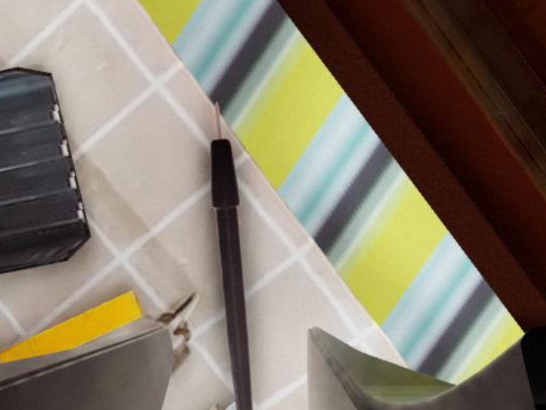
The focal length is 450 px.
Depth ordering question: the surface at (457, 208) in front of the black test probe at (228, 243) relative to the camera? -> nope
What is the depth value of the surface at (520, 7) (inches)? -> approx. 10.4 in
If you measured from the camera, would the surface at (140, 22) or the surface at (351, 202) be closer? -> the surface at (140, 22)
Report the depth value at the yellow strip at (64, 334). [inches] -> approx. 6.5 in
How far off is the surface at (26, 355) from whoever took this picture (inches)? -> approx. 6.5 in
